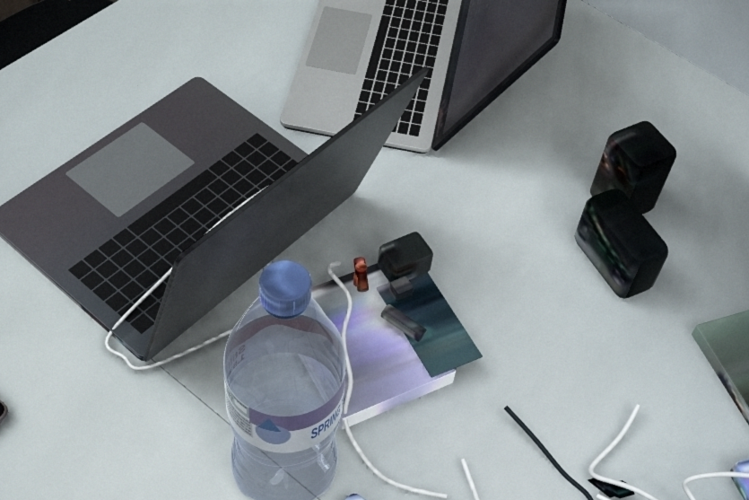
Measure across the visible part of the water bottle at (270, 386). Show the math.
Real size ≈ 9.6 cm
Endpoints: (224, 386), (344, 386)
Size in pixels = 344 - 224 = 120 px
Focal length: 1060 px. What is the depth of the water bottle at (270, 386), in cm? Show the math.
Depth = focal length × real size / size in pixels = 1060 × 9.6 / 120 = 84.8 cm
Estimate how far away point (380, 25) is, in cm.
137.6
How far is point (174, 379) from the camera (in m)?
1.061
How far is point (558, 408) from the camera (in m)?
1.077
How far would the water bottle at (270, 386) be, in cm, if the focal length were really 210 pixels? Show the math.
Depth = focal length × real size / size in pixels = 210 × 9.6 / 120 = 16.8 cm
